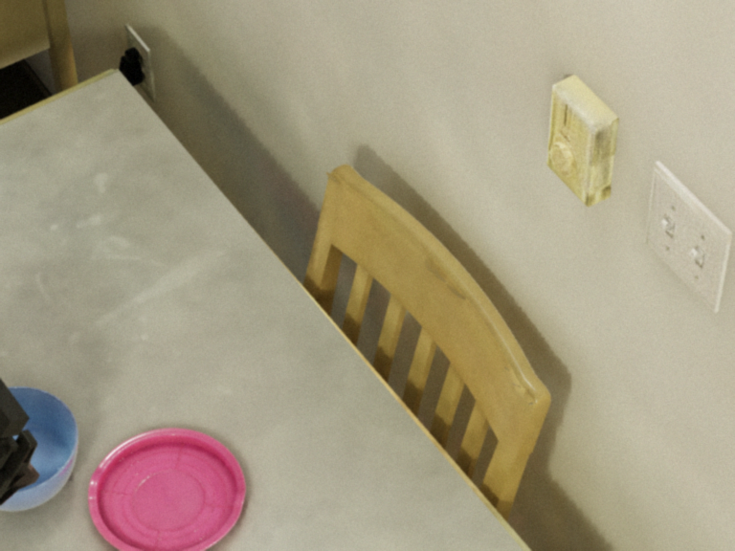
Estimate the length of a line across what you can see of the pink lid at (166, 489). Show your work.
Physical size ≈ 17.7 cm
Edges: (88, 489), (245, 489)
Size in pixels = 245 - 88 = 157 px
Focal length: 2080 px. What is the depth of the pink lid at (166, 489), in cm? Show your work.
Distance from the camera = focal length · physical size / size in pixels = 2080 · 17.7 / 157 = 234.5 cm
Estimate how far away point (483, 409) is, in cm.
235.7
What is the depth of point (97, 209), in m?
2.63
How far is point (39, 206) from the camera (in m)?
2.63
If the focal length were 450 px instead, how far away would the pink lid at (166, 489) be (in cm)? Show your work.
Distance from the camera = focal length · physical size / size in pixels = 450 · 17.7 / 157 = 50.7 cm
